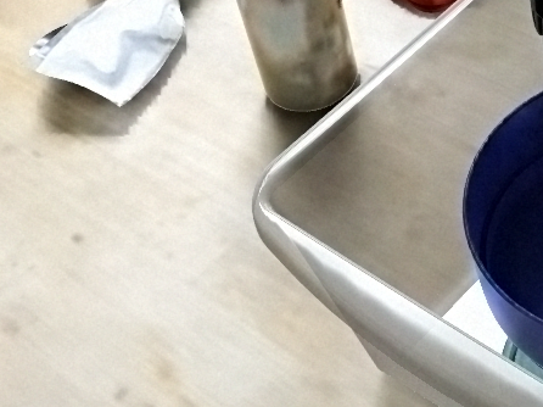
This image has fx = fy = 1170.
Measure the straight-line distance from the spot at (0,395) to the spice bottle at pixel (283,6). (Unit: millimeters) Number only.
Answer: 209
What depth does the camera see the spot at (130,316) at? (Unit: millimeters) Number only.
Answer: 517
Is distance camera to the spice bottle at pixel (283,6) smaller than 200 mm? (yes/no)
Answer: no
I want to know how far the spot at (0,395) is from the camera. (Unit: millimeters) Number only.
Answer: 505
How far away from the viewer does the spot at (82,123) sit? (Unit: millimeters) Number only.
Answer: 609
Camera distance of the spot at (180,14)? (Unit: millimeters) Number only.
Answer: 636
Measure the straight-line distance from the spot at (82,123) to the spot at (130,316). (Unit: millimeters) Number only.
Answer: 133
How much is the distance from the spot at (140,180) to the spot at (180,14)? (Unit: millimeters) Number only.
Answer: 111
